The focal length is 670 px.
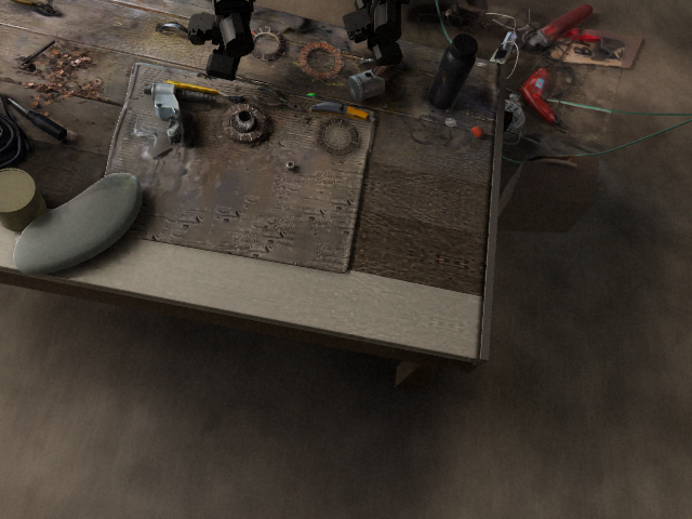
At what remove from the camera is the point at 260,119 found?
4.889ft

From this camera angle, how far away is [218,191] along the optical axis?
1.42m

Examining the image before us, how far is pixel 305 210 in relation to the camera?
1.44m

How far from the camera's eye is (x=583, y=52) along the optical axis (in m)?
2.59

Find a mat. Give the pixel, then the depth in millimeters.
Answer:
(301,230), 1417 millimeters

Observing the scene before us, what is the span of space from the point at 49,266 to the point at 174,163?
0.34m

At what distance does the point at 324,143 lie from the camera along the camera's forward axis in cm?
150.6

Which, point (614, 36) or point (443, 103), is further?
point (614, 36)

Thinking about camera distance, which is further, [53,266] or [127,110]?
[127,110]

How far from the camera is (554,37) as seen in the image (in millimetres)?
2551

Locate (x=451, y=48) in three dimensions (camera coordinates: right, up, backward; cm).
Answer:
(22.8, 45.8, -144.4)

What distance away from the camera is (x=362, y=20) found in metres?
1.46

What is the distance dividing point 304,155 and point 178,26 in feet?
1.40

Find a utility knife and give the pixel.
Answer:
(344,111)

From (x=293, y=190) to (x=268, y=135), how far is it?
0.483 feet

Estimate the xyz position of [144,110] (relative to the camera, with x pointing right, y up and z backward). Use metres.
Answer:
(-0.444, 0.327, -1.466)

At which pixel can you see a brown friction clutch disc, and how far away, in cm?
[335, 70], 159.2 cm

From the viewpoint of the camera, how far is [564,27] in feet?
8.45

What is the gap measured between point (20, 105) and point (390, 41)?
0.80 m

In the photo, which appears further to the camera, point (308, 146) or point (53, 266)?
point (308, 146)
